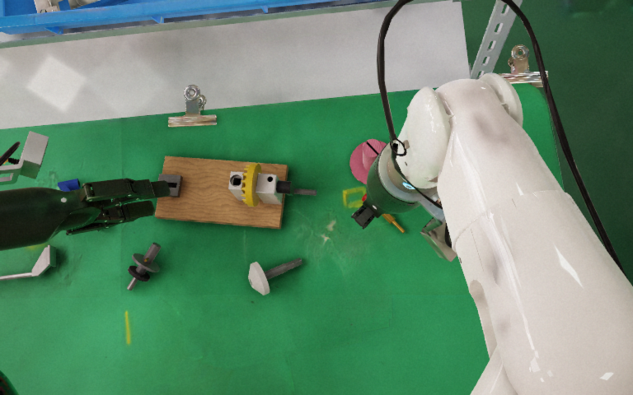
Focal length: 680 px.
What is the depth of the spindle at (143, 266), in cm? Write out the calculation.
True size ≈ 4.1 cm
Edges: (136, 253), (149, 277)
Size in pixels = √((149 − 136)² + (277 − 253)²) = 27 px
Distance = focal length × true size ÷ size in pixels = 680 × 4.1 ÷ 27 = 103.3 cm
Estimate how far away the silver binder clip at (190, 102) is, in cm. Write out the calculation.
True size ≈ 6.5 cm
Edges: (190, 84), (192, 125)
Size in pixels = √((192 − 190)² + (125 − 84)²) = 41 px
Distance = focal length × true size ÷ size in pixels = 680 × 6.5 ÷ 41 = 107.8 cm
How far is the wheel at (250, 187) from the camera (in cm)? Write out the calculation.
True size ≈ 6.1 cm
Edges: (249, 206), (252, 163)
Size in pixels = √((252 − 249)² + (206 − 163)²) = 43 px
Distance = focal length × true size ÷ size in pixels = 680 × 6.1 ÷ 43 = 96.5 cm
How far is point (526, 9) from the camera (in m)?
1.959
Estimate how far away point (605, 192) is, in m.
1.802
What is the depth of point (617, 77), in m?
1.882
